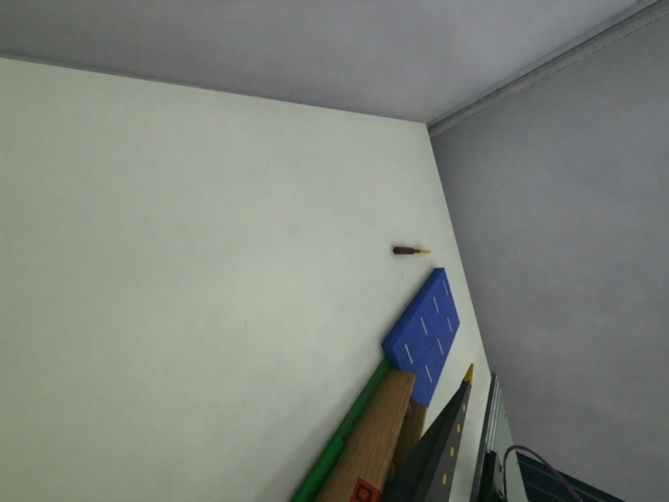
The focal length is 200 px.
Tell me how much more distant point (544, 279) is than the prow at (428, 476).
30.3 cm
Tell me how much more distant point (610, 445) is than point (185, 50).
35.9 cm
Tell me how much more distant point (445, 100) is than point (155, 148).
25.6 cm
Depth to point (138, 489), please.
10.5 cm
Along the viewing direction, how far away is point (533, 313)?
49.7 cm
Say how far the prow at (428, 476) is from point (533, 313).
54.0 cm
How far is point (445, 100) away from point (185, 50)?
42.5 cm
